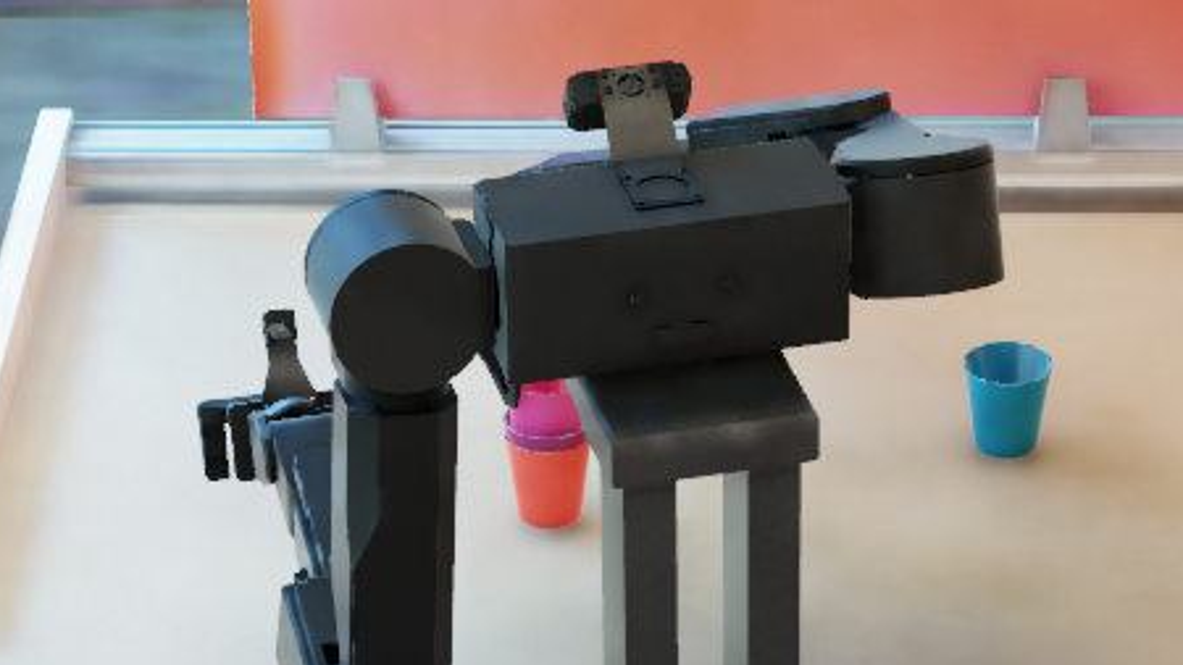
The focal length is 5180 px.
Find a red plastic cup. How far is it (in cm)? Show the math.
Position in the image: (545, 482)
Edge pixels: (512, 480), (586, 487)
Size in pixels = √((586 - 512)² + (487 - 480)²) = 74 px
Real size ≈ 6.5 cm
Depth = focal length × real size / size in pixels = 5180 × 6.5 / 74 = 455.0 cm
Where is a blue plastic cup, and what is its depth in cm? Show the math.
Position in the image: (997, 413)
Edge pixels: (1008, 341), (1008, 459)
Size in pixels = 459 - 341 = 118 px
Real size ≈ 10.8 cm
Depth = focal length × real size / size in pixels = 5180 × 10.8 / 118 = 474.1 cm
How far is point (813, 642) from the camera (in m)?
4.370
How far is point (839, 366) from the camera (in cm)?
476.5
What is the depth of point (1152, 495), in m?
4.557
